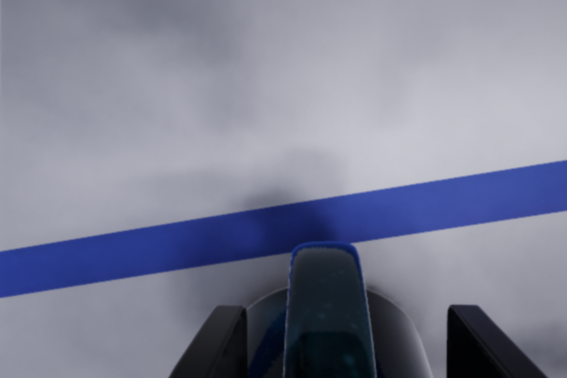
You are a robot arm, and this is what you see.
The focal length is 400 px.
Question: Say how far the tool tip is from pixel <508, 139>. No need to be exact. Write numbers in words.
Answer: Four inches

Question: Say how far the tool tip is from pixel <485, 207>. No need to be exact. Write numbers in words.
Answer: Four inches

Question: Say how far the tool tip is from pixel <24, 194>. No need to be exact. Write numbers in words.
Answer: Six inches

